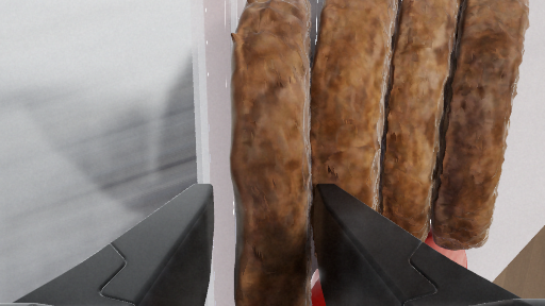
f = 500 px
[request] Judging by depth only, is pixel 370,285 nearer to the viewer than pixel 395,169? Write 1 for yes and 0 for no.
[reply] 1
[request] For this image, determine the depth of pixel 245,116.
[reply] 8.7 centimeters
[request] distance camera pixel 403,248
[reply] 7.6 centimeters
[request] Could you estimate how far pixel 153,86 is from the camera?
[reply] 15.9 centimeters
